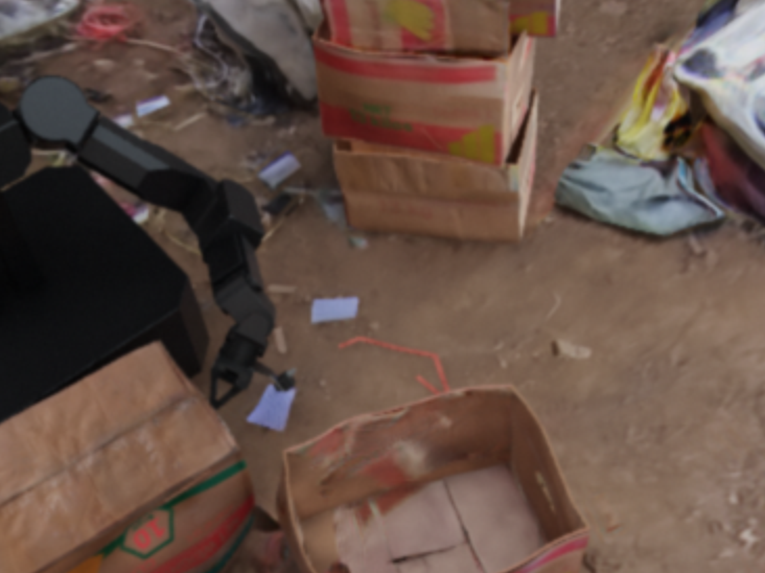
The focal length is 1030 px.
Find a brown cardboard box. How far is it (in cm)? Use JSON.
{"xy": [398, 467], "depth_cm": 188.9}
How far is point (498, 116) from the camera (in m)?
2.091
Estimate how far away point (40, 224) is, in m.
2.272
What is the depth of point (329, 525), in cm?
191.4
